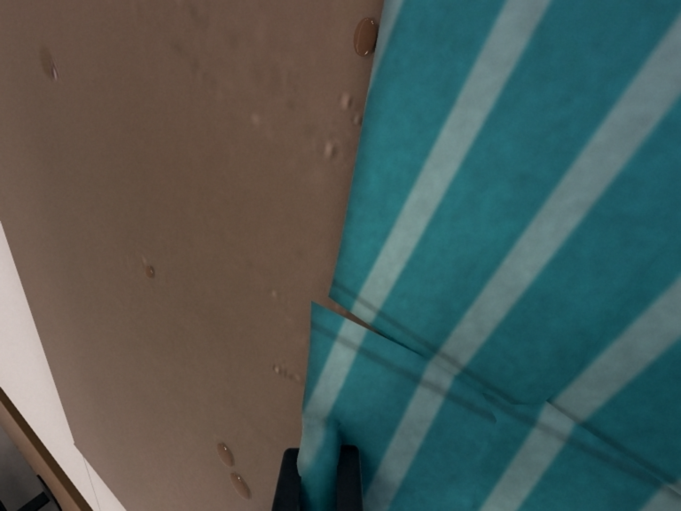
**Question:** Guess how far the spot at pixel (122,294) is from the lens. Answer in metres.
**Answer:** 0.223 metres

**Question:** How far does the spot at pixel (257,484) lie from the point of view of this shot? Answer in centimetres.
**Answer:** 21.3 centimetres

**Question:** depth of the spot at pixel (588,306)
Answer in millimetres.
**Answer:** 69 millimetres

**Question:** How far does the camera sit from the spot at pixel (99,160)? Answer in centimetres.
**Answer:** 17.7 centimetres

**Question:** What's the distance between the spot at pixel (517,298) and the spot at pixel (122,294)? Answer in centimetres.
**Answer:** 23.4 centimetres

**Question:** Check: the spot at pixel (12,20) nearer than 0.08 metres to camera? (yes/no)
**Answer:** No

